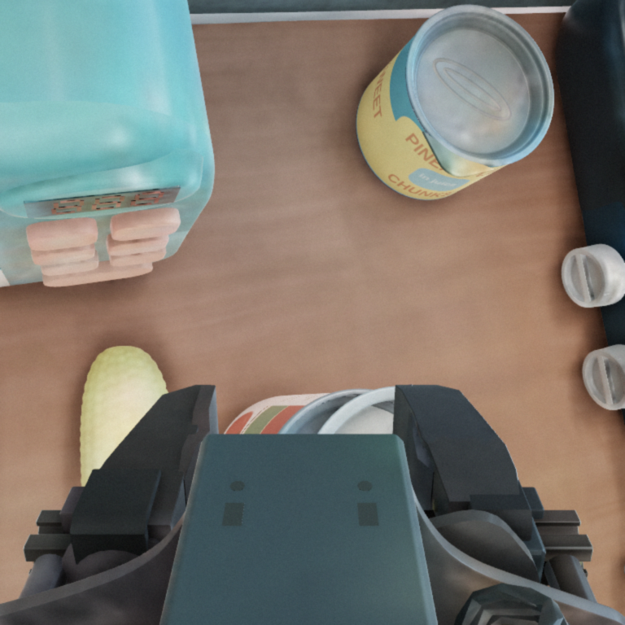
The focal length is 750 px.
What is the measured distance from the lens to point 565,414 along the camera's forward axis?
13.61 inches

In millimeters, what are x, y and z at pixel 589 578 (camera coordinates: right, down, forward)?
(126, 120, 340)

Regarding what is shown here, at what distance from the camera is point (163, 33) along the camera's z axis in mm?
167

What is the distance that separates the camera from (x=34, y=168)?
14.7 cm

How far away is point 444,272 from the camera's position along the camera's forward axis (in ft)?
1.099

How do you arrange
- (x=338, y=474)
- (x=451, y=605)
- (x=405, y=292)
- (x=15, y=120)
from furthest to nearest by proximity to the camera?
1. (x=405, y=292)
2. (x=15, y=120)
3. (x=451, y=605)
4. (x=338, y=474)

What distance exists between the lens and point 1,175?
0.481 ft

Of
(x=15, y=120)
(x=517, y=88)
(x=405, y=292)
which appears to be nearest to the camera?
(x=15, y=120)

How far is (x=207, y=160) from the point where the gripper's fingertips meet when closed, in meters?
0.068

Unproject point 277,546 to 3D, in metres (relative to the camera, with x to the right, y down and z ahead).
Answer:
(-0.004, 0.025, 0.080)

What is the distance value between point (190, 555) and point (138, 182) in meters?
0.100

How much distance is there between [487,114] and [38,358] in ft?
0.640

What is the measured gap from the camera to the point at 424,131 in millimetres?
279

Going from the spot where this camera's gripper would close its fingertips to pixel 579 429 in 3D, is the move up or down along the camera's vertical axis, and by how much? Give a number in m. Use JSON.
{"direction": "down", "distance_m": 0.027}

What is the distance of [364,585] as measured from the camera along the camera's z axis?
0.246 feet

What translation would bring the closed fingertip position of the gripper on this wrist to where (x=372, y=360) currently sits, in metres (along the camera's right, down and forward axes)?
(0.026, -0.006, 0.148)

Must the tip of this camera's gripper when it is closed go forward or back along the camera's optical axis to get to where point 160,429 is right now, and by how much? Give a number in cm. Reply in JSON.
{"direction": "back", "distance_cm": 2.2}

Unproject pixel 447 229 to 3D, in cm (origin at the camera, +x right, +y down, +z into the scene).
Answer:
(6.1, -3.7, 33.8)

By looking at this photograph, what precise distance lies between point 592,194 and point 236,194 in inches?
6.52

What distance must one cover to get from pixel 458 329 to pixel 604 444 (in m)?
0.091

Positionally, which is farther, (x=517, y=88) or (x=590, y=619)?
(x=517, y=88)

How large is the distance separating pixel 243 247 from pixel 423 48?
10.5 cm

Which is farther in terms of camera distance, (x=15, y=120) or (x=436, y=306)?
(x=436, y=306)

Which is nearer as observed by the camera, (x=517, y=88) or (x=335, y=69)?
(x=517, y=88)

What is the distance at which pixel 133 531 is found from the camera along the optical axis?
0.123 m

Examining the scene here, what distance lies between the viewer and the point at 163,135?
6.33 inches

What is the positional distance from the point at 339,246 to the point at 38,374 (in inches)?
5.18
